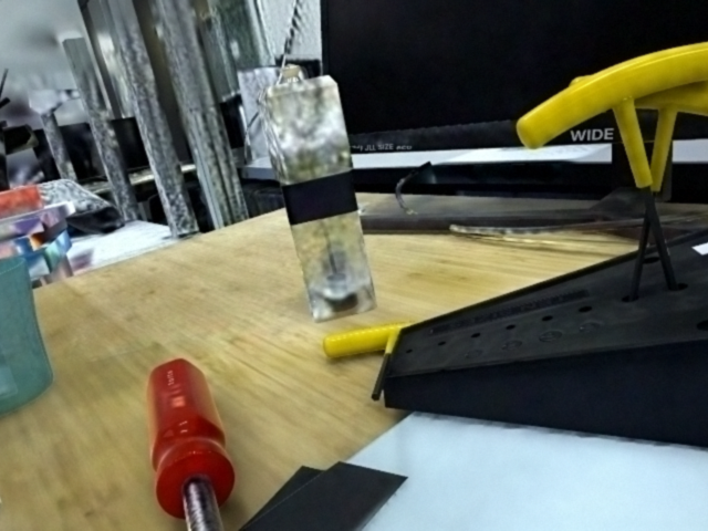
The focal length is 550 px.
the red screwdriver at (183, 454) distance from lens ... 8 in
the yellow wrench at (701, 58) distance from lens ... 8 in
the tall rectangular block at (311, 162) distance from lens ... 13 in
